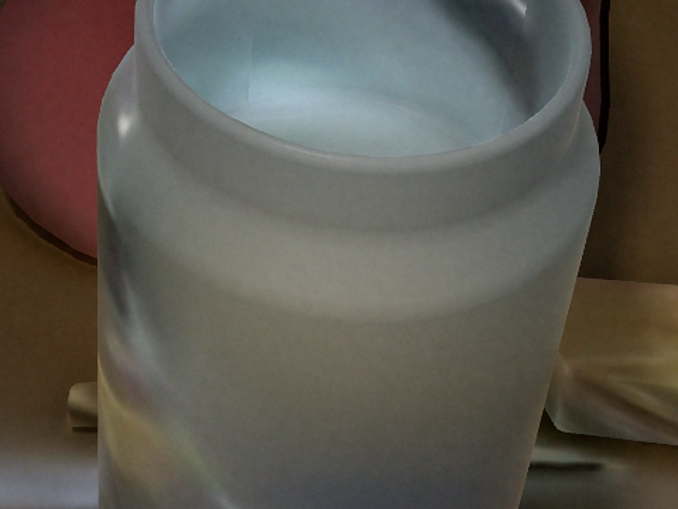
The spot at pixel (x=95, y=27) is how far from the spot at pixel (x=561, y=325)?
A. 5.9cm B. 22.6cm C. 11.6cm D. 44.1cm
B
How far do you reckon the spot at pixel (x=328, y=44) is from the spot at pixel (x=198, y=0)?
3.3cm
How far is the spot at pixel (x=283, y=153) from me, looking through this camera?
A. 114.8cm B. 27.0cm C. 55.7cm
B
Estimate how far the spot at pixel (x=283, y=153) lies from the spot at pixel (x=201, y=116) in the physical scene.
A. 11.6cm B. 2.9cm C. 5.8cm D. 1.4cm
D
Out of the spot at pixel (x=201, y=116) and the spot at pixel (x=561, y=325), which one is the farther away?
A. the spot at pixel (x=201, y=116) B. the spot at pixel (x=561, y=325)
B
Which lies at the greater depth: the spot at pixel (x=198, y=0) or the spot at pixel (x=95, y=27)?
A. the spot at pixel (x=95, y=27) B. the spot at pixel (x=198, y=0)
A
